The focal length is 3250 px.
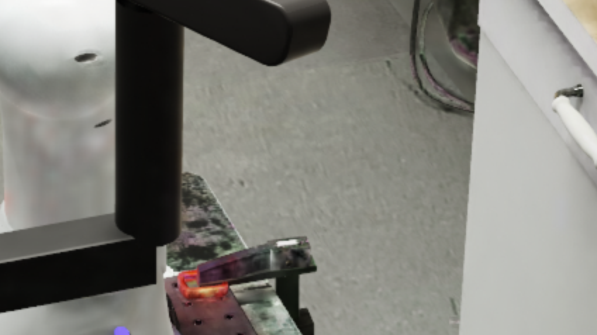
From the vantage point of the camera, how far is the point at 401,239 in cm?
403.4

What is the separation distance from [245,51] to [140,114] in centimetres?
8.4

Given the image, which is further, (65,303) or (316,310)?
(316,310)

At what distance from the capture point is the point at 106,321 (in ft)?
7.52

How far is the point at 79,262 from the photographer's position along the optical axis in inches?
60.60

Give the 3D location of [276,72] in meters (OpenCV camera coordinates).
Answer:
(-0.029, -0.127, 4.352)

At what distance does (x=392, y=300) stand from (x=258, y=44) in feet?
8.21

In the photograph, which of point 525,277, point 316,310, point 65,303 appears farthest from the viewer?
point 316,310

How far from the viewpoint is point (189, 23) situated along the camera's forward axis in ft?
4.78

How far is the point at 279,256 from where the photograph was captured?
99.80 inches

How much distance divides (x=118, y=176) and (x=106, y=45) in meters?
0.58

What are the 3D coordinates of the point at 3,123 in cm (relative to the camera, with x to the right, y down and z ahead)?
(-20.3, -3.1, 224.7)

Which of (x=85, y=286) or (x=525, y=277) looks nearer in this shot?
(x=85, y=286)

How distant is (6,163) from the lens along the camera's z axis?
2269 millimetres

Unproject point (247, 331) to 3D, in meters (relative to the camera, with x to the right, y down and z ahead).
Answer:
(-0.040, 0.126, 2.502)

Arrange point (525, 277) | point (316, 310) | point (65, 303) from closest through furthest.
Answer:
point (65, 303)
point (525, 277)
point (316, 310)

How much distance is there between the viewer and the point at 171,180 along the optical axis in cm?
153.0

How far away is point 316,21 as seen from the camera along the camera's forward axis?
1.44 meters

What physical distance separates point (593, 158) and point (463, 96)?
1.57 m

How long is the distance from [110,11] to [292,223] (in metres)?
1.96

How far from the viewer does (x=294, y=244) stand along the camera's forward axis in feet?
8.33

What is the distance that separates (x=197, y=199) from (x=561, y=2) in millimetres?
375
